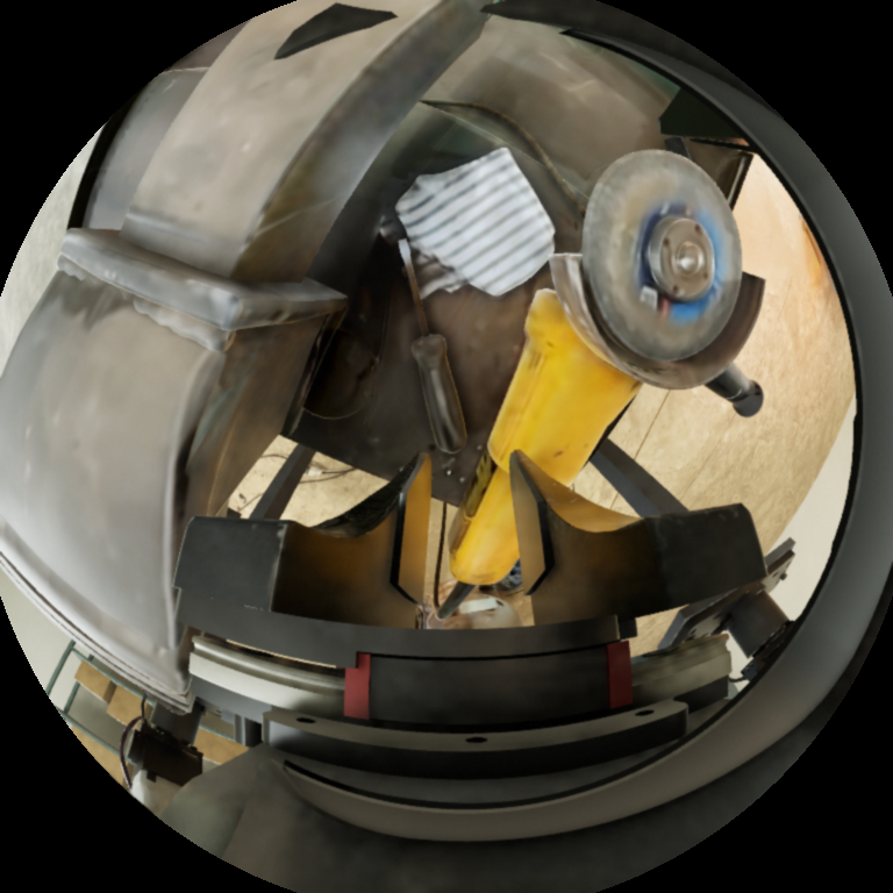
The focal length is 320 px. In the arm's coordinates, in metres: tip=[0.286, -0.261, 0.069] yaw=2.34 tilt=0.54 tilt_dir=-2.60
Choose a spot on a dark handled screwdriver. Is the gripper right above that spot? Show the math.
Dark handled screwdriver: pixel (451, 420)
Going straight down, the gripper lands at: (453, 407)
Error right in the image ≈ -0.002 m
Error up in the image ≈ -0.008 m
Image right, in the arm's axes = (cos(yaw), sin(yaw)) = (cos(2.34), sin(2.34)) = (-0.696, 0.718)
Image up, in the arm's axes = (-sin(yaw), cos(yaw)) = (-0.718, -0.696)
Move = error right × image right + error up × image up = -0.002 × (-0.696, 0.718) + (-0.008) × (-0.718, -0.696) = (0.007, 0.004) m
Target = tip + move = (0.286, -0.261) + (0.007, 0.004) = (0.293, -0.257) m
Distance to move = √(0.007² + 0.004²) = 0.008 m
Lined up (within 0.02 m)? 0.008 < 0.02, so yes
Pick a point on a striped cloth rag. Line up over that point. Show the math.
Striped cloth rag: pixel (495, 213)
Going straight down, the gripper lands at: (453, 407)
Error right in the image ≈ 0.031 m
Error up in the image ≈ 0.117 m
Image right, in the arm's axes = (cos(yaw), sin(yaw)) = (cos(2.34), sin(2.34)) = (-0.696, 0.718)
Image up, in the arm's axes = (-sin(yaw), cos(yaw)) = (-0.718, -0.696)
Move = error right × image right + error up × image up = 0.031 × (-0.696, 0.718) + 0.117 × (-0.718, -0.696) = (-0.106, -0.059) m
Target = tip + move = (0.286, -0.261) + (-0.106, -0.059) = (0.180, -0.320) m
Distance to move = √((-0.106)² + (-0.059)²) = 0.121 m
Lined up before moving (within 0.02 m)? 0.121 ≥ 0.02, so no
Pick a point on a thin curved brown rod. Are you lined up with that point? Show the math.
Thin curved brown rod: pixel (558, 177)
Going straight down, the gripper lands at: (453, 407)
Error right in the image ≈ 0.075 m
Error up in the image ≈ 0.148 m
Image right, in the arm's axes = (cos(yaw), sin(yaw)) = (cos(2.34), sin(2.34)) = (-0.696, 0.718)
Image up, in the arm's axes = (-sin(yaw), cos(yaw)) = (-0.718, -0.696)
Move = error right × image right + error up × image up = 0.075 × (-0.696, 0.718) + 0.148 × (-0.718, -0.696) = (-0.158, -0.049) m
Target = tip + move = (0.286, -0.261) + (-0.158, -0.049) = (0.128, -0.310) m
Distance to move = √((-0.158)² + (-0.049)²) = 0.165 m
Lined up (within 0.02 m)? 0.165 ≥ 0.02, so no
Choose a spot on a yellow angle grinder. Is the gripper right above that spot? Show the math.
Yellow angle grinder: pixel (633, 293)
Going straight down, the gripper lands at: (453, 407)
Error right in the image ≈ 0.069 m
Error up in the image ≈ 0.070 m
Image right, in the arm's axes = (cos(yaw), sin(yaw)) = (cos(2.34), sin(2.34)) = (-0.696, 0.718)
Image up, in the arm's axes = (-sin(yaw), cos(yaw)) = (-0.718, -0.696)
Move = error right × image right + error up × image up = 0.069 × (-0.696, 0.718) + 0.070 × (-0.718, -0.696) = (-0.098, 0.001) m
Target = tip + move = (0.286, -0.261) + (-0.098, 0.001) = (0.188, -0.260) m
Distance to move = √((-0.098)² + 0.001²) = 0.098 m
Lined up (within 0.02 m)? 0.098 ≥ 0.02, so no
